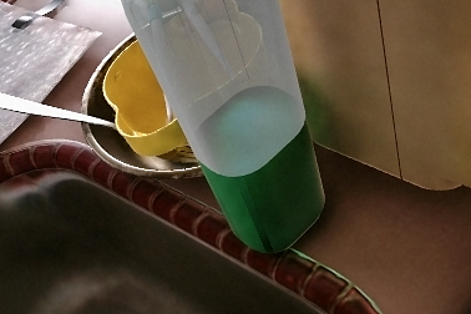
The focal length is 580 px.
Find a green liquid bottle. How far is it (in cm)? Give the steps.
Location: (256, 96)
Edges: (174, 114), (297, 81)
Span in pixels = sqrt((297 - 174)^2 + (114 - 81)^2) = 127 px
Actual span: about 5.7 cm
Depth = focal length * actual span / span in pixels = 580 * 5.7 / 127 = 26.0 cm
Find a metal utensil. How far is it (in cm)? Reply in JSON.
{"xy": [15, 104], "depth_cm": 40.1}
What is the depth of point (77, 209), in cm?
47.6
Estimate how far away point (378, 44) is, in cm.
23.8
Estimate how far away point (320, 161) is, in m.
0.362
